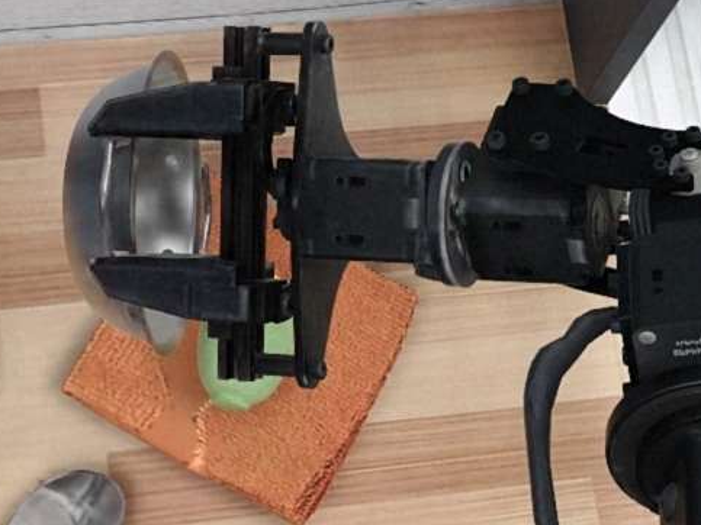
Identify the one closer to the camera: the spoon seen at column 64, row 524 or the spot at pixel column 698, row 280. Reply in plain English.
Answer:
the spot at pixel column 698, row 280
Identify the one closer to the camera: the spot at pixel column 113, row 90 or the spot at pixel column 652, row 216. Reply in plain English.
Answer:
the spot at pixel column 652, row 216
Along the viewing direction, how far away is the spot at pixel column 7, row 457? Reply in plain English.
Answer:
Roughly 68.2 cm.
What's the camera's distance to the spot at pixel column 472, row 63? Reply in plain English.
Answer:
Its depth is about 75.5 cm.
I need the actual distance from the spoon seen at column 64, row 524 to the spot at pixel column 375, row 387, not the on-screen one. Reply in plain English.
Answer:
Best guess: 13.0 cm.
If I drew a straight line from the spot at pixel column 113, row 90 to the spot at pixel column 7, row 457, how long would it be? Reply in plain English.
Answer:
I get 18.4 cm.
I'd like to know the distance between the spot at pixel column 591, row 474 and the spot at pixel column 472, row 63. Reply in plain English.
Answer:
17.9 cm
